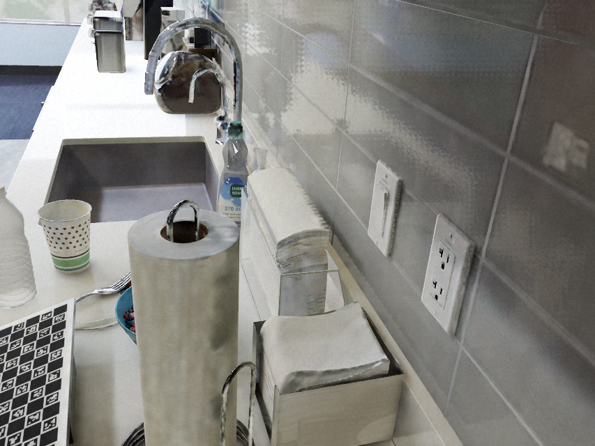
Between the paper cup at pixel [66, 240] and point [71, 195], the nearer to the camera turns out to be the paper cup at pixel [66, 240].
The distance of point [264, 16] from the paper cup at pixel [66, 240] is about 705 millimetres.
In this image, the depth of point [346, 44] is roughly 828 millimetres.
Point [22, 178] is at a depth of 1379 millimetres.
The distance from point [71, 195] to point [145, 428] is 1266 millimetres.
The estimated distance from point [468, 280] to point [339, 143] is 396 millimetres.
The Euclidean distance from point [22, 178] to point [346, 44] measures 938 millimetres.
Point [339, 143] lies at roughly 887 millimetres from the camera.
